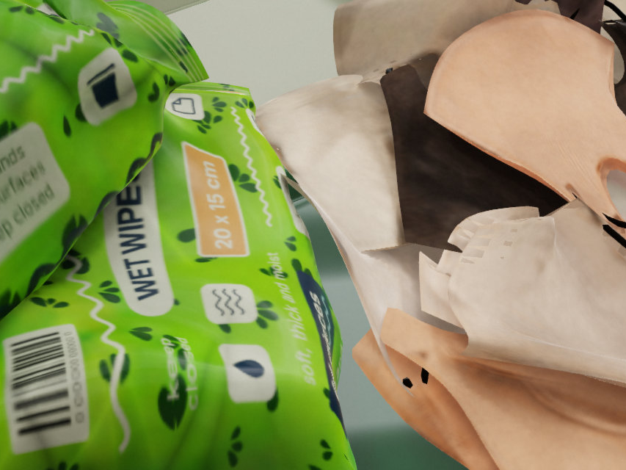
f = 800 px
<question>how far away is the surface at column 324, row 123 from the camera in this shot
A. 66.9 cm B. 16.6 cm C. 33.3 cm</question>
<answer>C</answer>
<question>What's the camera's distance to the white mask at column 525, row 287?
A. 41.7 cm B. 27.3 cm C. 17.9 cm D. 63.6 cm</question>
<answer>B</answer>
<question>Measure the straight-line distance from the white mask at column 525, row 287 to the peach mask at column 538, row 125.
A. 8.5 cm B. 17.2 cm</question>
<answer>A</answer>
<question>Which is more close to camera, the peach mask at column 538, row 125 or the surface at column 179, row 369?
A. the peach mask at column 538, row 125 B. the surface at column 179, row 369</question>
<answer>B</answer>
<question>Distance of the surface at column 562, row 460 from the lens?
A. 24.7 cm B. 16.8 cm</question>
<answer>A</answer>
